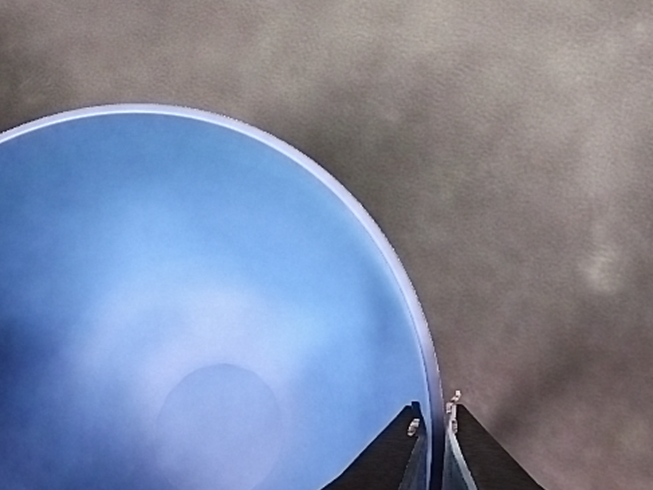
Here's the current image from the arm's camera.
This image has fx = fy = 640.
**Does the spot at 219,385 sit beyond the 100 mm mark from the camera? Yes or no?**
yes

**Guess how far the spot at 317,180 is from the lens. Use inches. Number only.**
5.5

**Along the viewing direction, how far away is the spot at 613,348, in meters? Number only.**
0.202

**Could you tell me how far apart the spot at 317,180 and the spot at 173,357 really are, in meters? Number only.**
0.095

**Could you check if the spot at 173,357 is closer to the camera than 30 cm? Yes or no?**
yes

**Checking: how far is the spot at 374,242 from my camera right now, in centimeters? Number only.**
13.2

